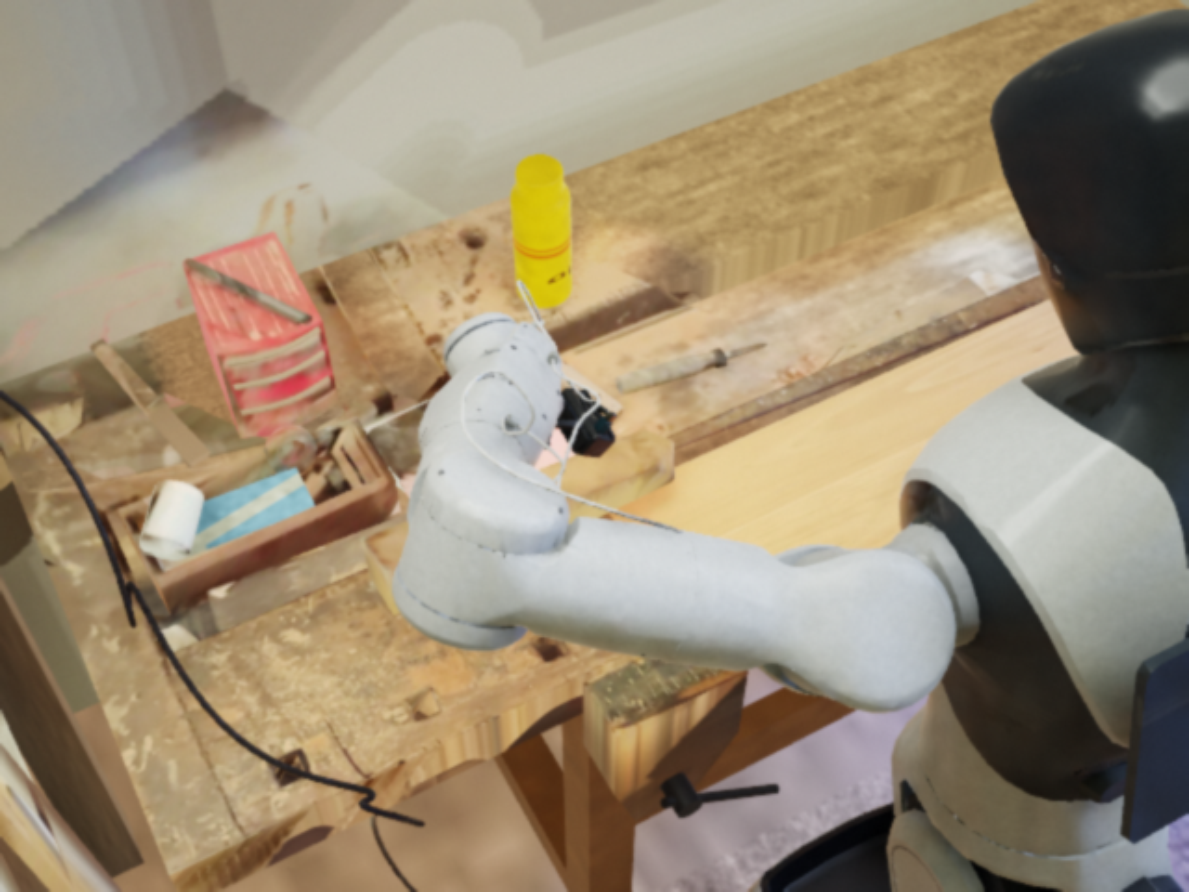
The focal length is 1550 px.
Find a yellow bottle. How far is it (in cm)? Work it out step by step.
Position in the image: (534, 249)
Edges: (512, 246), (572, 244)
Span in pixels = √((572 - 512)² + (246 - 244)²) = 60 px
True span ≈ 6.9 cm
Distance from the camera = focal length × true span / span in pixels = 1550 × 6.9 / 60 = 178.2 cm
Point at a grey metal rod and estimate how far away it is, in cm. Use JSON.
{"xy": [287, 309], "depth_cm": 165.4}
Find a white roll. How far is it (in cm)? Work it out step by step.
Position in the image: (173, 539)
Edges: (162, 559), (181, 481)
Span in pixels = √((181 - 162)² + (559 - 481)²) = 80 px
True span ≈ 8.5 cm
Distance from the camera = focal length × true span / span in pixels = 1550 × 8.5 / 80 = 164.7 cm
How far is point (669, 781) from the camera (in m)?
1.677
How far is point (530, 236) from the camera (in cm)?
176.0
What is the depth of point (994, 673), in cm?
118.0
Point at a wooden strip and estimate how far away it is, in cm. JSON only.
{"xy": [123, 372], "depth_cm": 178.6}
